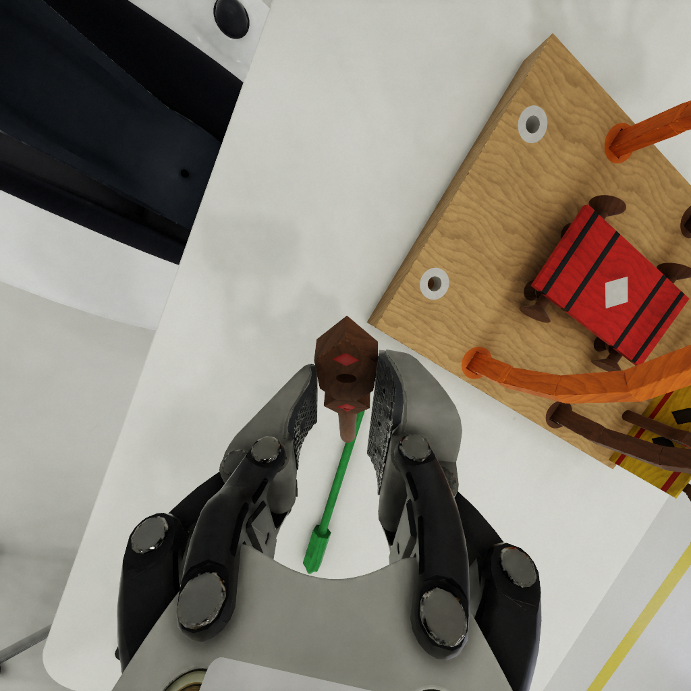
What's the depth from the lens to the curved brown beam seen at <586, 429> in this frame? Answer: about 246 millimeters
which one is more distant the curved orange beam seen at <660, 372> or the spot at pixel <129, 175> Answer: the spot at pixel <129, 175>
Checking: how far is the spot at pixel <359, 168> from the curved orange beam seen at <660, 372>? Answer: about 220 millimeters
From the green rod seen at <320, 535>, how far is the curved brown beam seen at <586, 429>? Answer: about 249 millimeters
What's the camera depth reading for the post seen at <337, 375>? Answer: about 127 millimeters
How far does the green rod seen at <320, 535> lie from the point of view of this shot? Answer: about 280 millimeters
